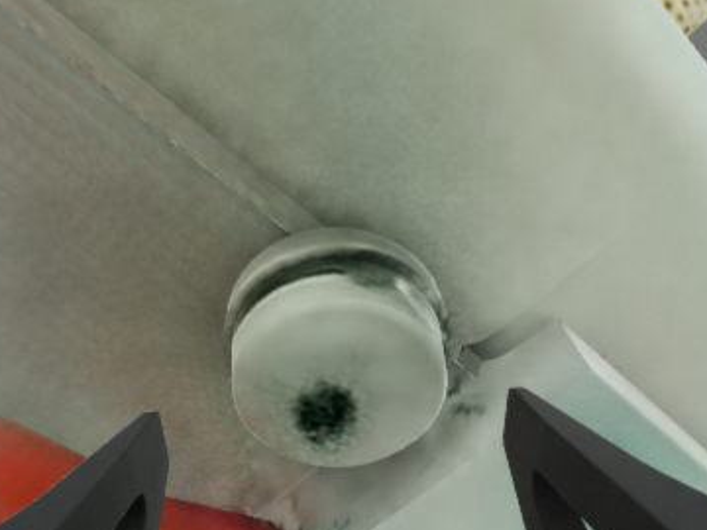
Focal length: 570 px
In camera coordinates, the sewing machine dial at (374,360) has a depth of 11.7 cm.
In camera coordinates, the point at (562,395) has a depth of 13.3 cm.
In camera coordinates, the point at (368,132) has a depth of 11.9 cm.
